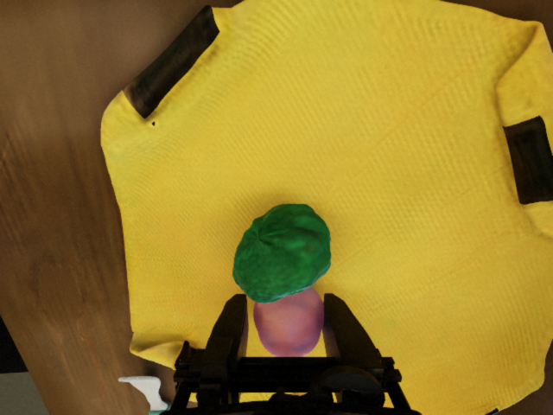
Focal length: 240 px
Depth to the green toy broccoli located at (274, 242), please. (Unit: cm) 10.8 cm.
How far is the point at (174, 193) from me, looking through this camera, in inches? 5.5 in.
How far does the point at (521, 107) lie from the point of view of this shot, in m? 0.118 m.
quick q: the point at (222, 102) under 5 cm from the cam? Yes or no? No.
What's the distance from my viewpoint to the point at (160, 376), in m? 0.184 m.
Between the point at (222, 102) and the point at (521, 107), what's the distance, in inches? 5.8 in.
